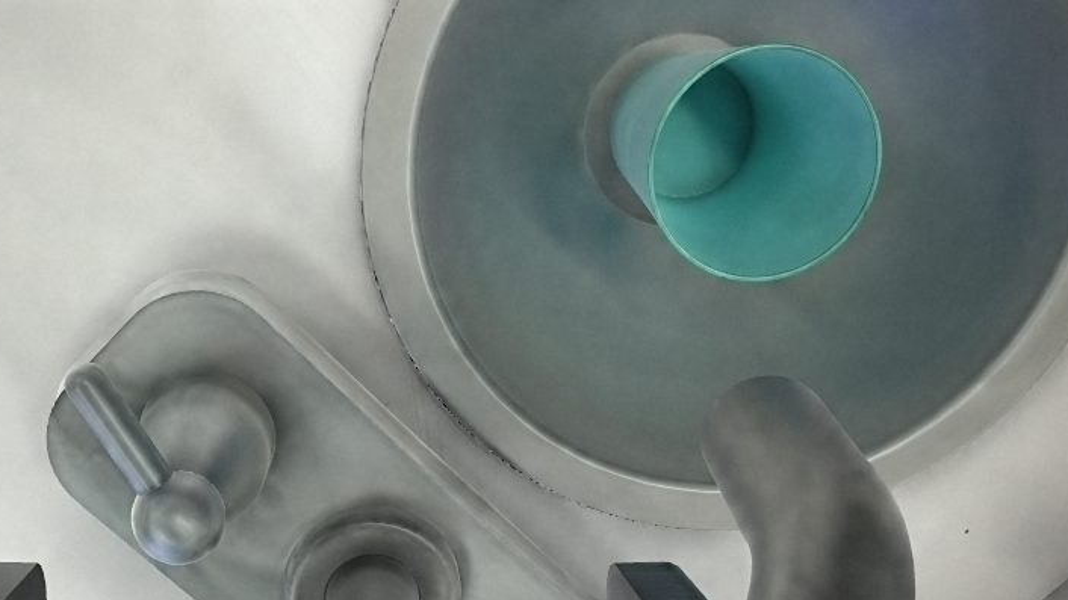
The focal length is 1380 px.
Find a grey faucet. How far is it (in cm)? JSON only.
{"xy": [825, 494], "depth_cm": 17.5}
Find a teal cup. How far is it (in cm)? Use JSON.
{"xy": [695, 126], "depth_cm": 34.5}
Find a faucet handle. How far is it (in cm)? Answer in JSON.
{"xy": [203, 484], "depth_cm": 24.6}
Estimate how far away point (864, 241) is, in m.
0.342
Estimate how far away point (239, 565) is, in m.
0.301
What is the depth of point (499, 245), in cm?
33.6
